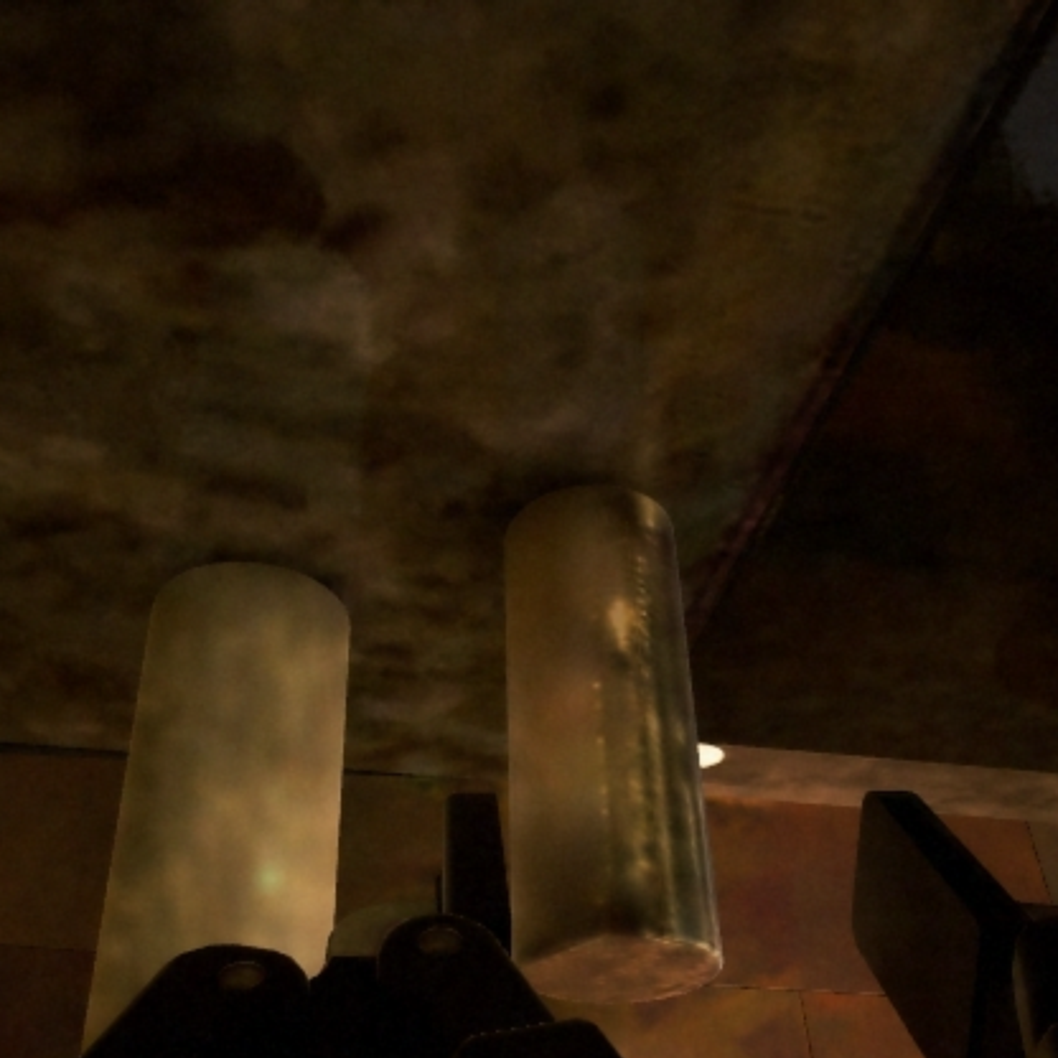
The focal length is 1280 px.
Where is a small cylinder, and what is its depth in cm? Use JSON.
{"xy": [642, 825], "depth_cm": 17.9}
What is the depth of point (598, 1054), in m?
0.10
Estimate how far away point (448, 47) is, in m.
0.15
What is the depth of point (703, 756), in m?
0.29
